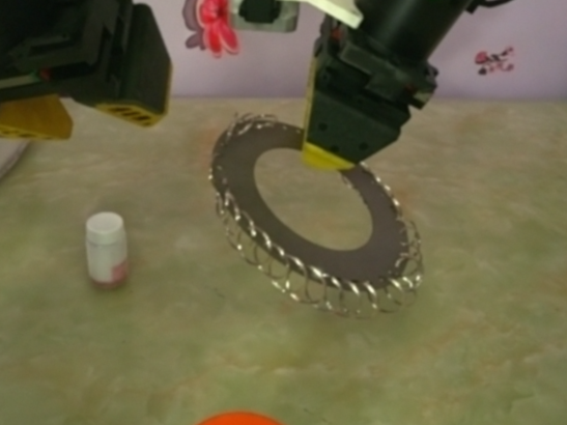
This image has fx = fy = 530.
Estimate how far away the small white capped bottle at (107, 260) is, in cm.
38.1
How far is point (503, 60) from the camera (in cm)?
80.8
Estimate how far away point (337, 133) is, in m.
0.321
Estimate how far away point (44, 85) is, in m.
0.234
